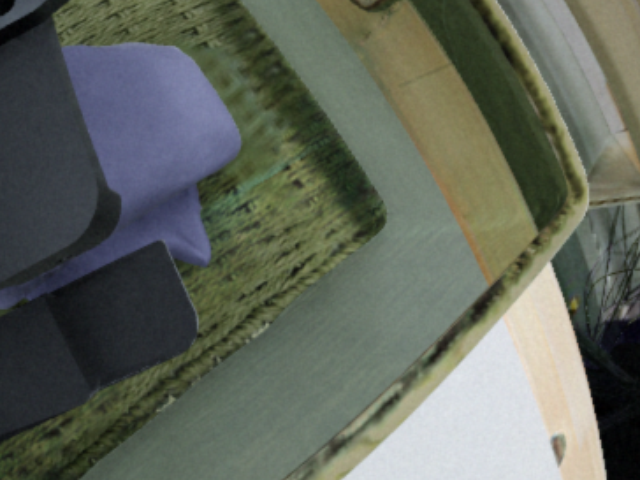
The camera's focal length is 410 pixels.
1. I'd like the distance from the camera to the surface at (67,287).
Roughly 64 millimeters.
2. Quick one: depth of the surface at (440,401)?
Roughly 230 millimeters.
3. How far apart are the surface at (276,169) and the surface at (50,299) in real space, point to point?
Roughly 143 millimeters.
4. Report the depth value at the surface at (322,173).
Roughly 204 millimeters.
